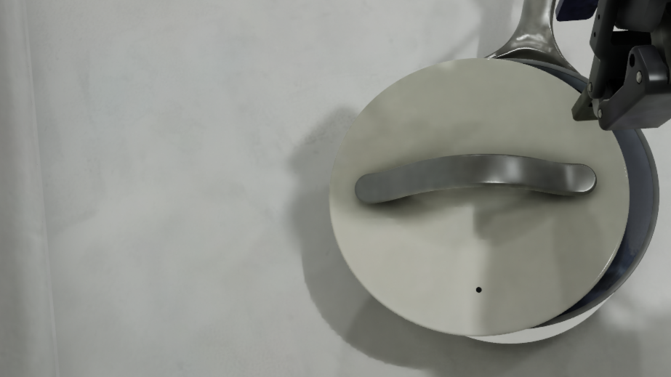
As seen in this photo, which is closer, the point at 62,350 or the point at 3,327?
the point at 3,327

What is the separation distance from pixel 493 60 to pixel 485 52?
0.139 meters

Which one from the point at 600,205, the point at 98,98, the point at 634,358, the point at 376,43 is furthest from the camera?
the point at 98,98

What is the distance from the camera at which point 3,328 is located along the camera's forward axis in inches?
21.26

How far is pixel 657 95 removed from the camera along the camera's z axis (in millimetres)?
255

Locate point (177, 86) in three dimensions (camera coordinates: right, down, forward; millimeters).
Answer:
(-167, -109, 666)

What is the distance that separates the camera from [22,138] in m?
0.661

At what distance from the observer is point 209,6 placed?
2.269 feet

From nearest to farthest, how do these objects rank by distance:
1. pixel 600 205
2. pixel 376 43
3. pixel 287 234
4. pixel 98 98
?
pixel 600 205 < pixel 287 234 < pixel 376 43 < pixel 98 98

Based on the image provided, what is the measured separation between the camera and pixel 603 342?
1.606ft

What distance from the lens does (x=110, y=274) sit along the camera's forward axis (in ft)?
2.002

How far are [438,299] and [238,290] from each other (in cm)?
22.5

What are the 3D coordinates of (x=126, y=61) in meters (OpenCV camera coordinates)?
(-0.231, -0.140, 0.693)

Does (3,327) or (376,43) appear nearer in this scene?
(3,327)

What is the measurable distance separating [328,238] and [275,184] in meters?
0.077

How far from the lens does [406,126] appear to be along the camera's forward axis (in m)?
0.462

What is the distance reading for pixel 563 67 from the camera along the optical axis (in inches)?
18.25

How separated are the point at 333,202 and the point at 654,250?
0.266m

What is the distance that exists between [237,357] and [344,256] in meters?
0.178

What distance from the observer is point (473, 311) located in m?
0.408

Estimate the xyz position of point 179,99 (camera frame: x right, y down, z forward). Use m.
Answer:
(-0.164, -0.093, 0.660)

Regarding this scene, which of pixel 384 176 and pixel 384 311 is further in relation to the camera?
pixel 384 311

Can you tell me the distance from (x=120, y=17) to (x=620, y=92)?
59.5 cm
